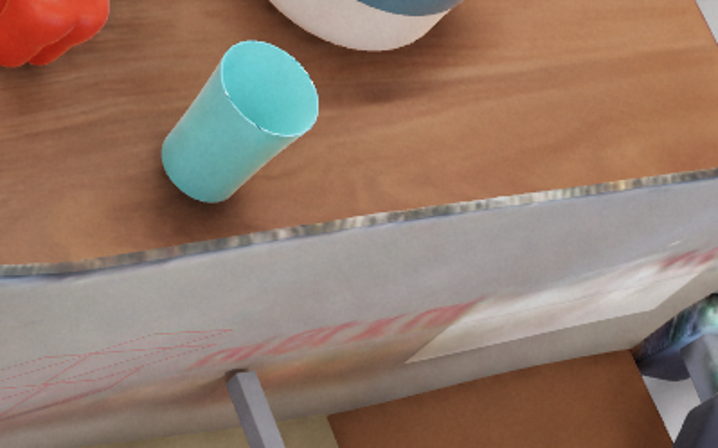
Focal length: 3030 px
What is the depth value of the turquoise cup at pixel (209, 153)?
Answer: approx. 4.3 ft
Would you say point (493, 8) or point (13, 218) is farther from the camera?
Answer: point (493, 8)
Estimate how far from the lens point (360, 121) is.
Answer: approx. 4.7 ft
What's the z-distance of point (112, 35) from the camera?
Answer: approx. 4.5 ft
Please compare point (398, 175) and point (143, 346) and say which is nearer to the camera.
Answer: point (143, 346)
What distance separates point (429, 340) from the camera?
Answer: approx. 4.7 ft
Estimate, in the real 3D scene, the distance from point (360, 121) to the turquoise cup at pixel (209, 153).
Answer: approx. 0.4 ft
